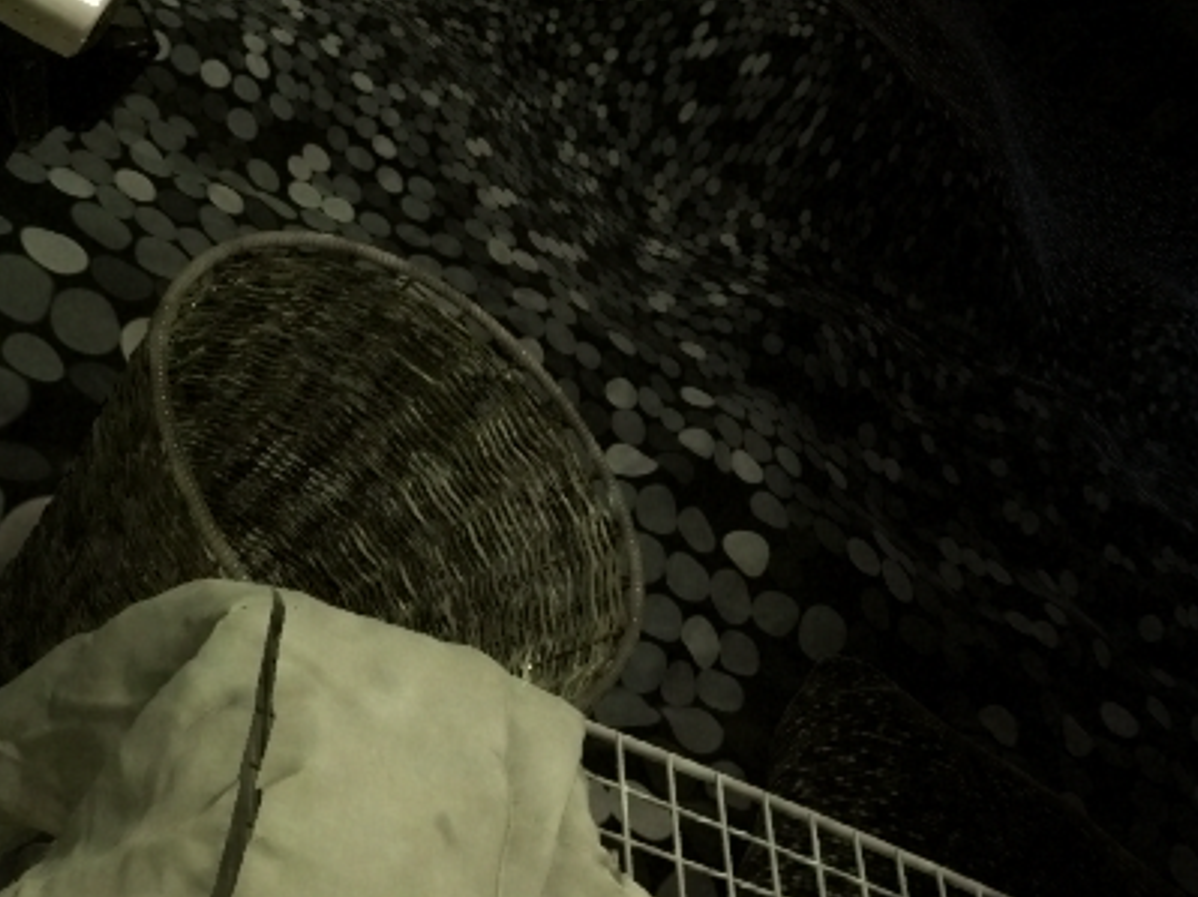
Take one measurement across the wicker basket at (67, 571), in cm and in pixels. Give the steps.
Real size: about 27.5 cm
Edge pixels: (72, 466), (615, 474)
Apparent size = sqrt((615 - 72)^2 + (474 - 466)^2) = 543 px
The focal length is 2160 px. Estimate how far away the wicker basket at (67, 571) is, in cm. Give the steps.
Depth = focal length * real size / apparent size = 2160 * 27.5 / 543 = 109.4 cm
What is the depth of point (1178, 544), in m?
2.162
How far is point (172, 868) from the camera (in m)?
0.714
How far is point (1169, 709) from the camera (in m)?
2.005
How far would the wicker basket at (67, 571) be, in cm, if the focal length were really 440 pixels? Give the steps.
Depth = focal length * real size / apparent size = 440 * 27.5 / 543 = 22.3 cm
